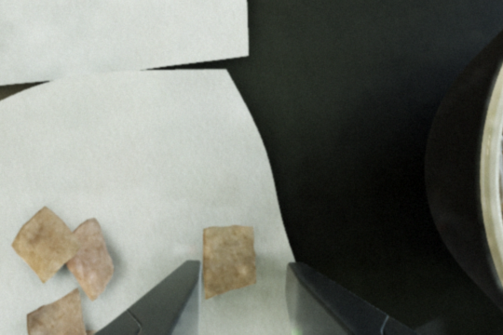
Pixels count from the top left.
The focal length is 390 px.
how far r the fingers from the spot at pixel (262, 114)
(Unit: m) 0.061 meters
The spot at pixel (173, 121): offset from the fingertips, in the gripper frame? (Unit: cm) Left 2.3 centimeters, up 3.9 centimeters, forward 4.0 centimeters
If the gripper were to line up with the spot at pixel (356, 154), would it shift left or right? Right
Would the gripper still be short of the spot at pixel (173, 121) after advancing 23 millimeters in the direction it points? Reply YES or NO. YES
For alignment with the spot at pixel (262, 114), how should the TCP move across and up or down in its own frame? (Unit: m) Right 0.009 meters, up 0.041 meters
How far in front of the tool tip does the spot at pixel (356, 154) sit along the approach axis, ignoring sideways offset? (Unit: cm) 4.1 centimeters
